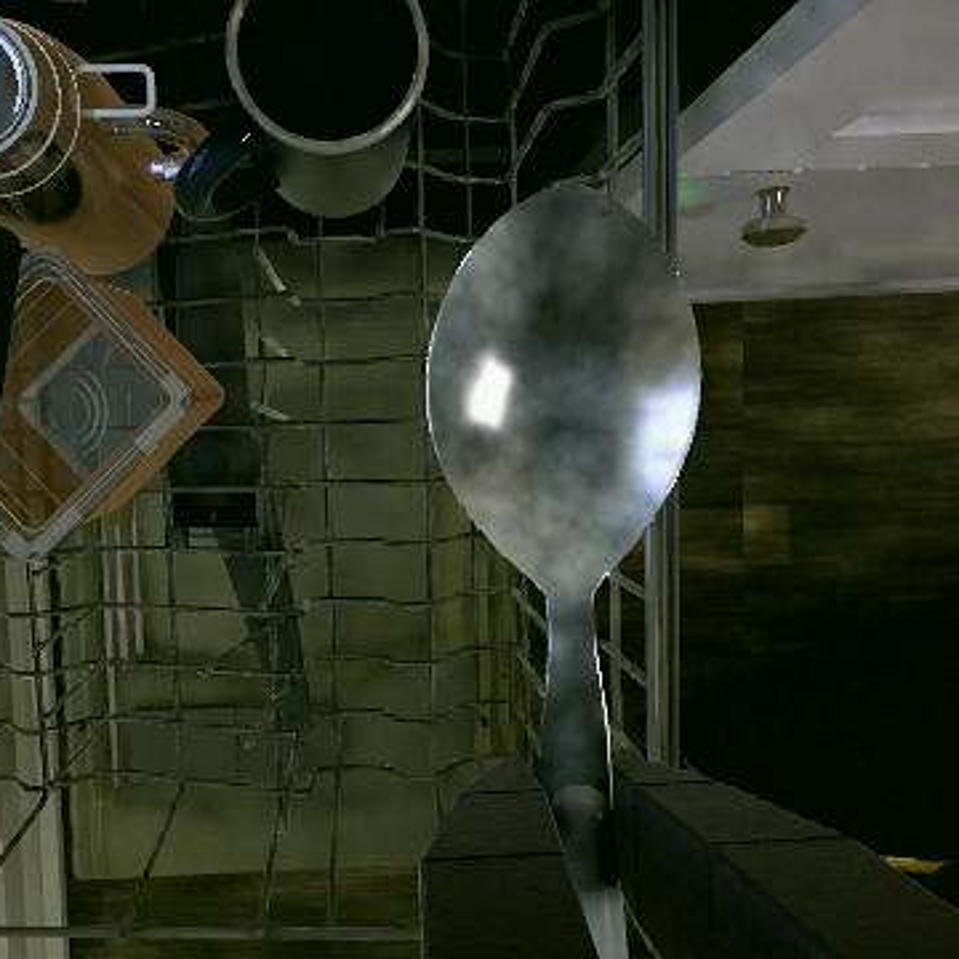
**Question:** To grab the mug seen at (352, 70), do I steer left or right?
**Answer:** left

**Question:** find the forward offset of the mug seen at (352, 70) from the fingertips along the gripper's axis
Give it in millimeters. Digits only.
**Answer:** 178

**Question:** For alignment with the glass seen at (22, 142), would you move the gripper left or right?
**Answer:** left

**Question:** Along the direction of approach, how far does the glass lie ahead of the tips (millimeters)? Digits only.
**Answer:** 159

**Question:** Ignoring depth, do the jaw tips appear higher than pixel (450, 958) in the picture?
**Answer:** yes

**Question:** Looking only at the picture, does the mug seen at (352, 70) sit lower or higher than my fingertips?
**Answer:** higher

